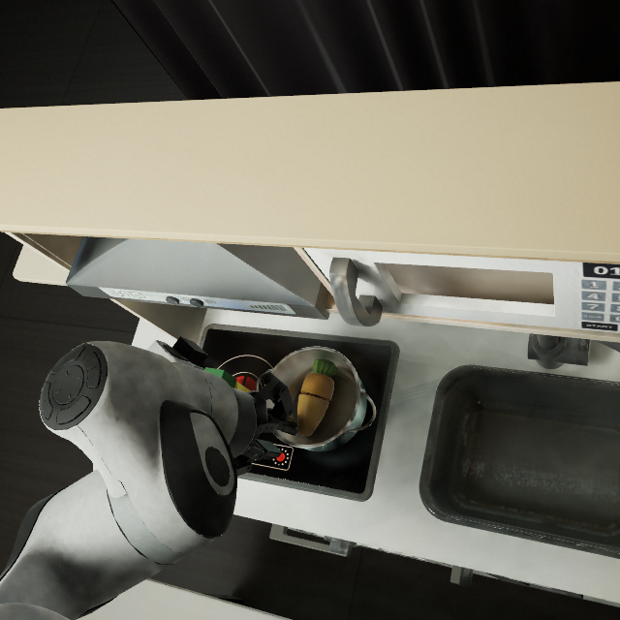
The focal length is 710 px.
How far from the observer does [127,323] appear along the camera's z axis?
1.752m

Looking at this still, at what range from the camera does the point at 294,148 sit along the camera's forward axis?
1.724ft

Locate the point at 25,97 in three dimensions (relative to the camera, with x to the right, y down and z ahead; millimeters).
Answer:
(-893, -668, 2244)

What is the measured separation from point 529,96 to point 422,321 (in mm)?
199

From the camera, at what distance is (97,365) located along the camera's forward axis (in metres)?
0.532

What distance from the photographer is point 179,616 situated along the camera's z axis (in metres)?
0.967

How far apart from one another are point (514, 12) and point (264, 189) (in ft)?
3.555

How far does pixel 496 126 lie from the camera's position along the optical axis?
47.2 centimetres

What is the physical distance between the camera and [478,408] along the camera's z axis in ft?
2.845

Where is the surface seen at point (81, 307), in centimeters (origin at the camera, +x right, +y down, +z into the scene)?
(-58.2, -0.6, 182.4)

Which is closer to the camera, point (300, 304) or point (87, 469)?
point (300, 304)

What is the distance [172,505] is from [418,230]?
26.0 centimetres

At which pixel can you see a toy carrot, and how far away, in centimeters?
(315, 410), 83.8 centimeters

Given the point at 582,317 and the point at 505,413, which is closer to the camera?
the point at 582,317

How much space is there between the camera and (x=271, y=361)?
922mm

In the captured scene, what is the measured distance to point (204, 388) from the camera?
63.1cm

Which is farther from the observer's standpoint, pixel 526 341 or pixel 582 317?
pixel 526 341

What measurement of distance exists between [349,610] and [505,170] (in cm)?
106.8
